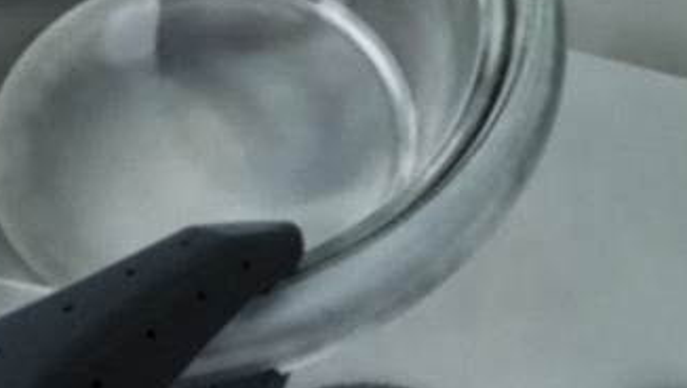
(1) What distance separates the surface at <36, 159> from the camera?
[A] 22 cm
[B] 86 cm
[C] 44 cm
Solution: [A] 22 cm
(2) How far from the surface at <473, 292> is the surface at <652, 239>?
[A] 6 cm
[B] 12 cm
Solution: [B] 12 cm
(3) in the picture how much farther away the surface at <473, 292> is than the surface at <306, 184>
[A] 6 cm
[B] 11 cm
Solution: [A] 6 cm
(4) depth of the surface at <127, 308>
[A] 7 cm
[B] 2 cm
[C] 12 cm
[D] 4 cm
Solution: [A] 7 cm
(5) What depth does the camera see the surface at <652, 239> at?
[A] 114 cm
[B] 73 cm
[C] 31 cm
[D] 47 cm
Solution: [C] 31 cm
(6) How much distance separates the camera from the surface at <47, 157>?
[A] 12 cm
[B] 41 cm
[C] 6 cm
[D] 22 cm
Solution: [D] 22 cm
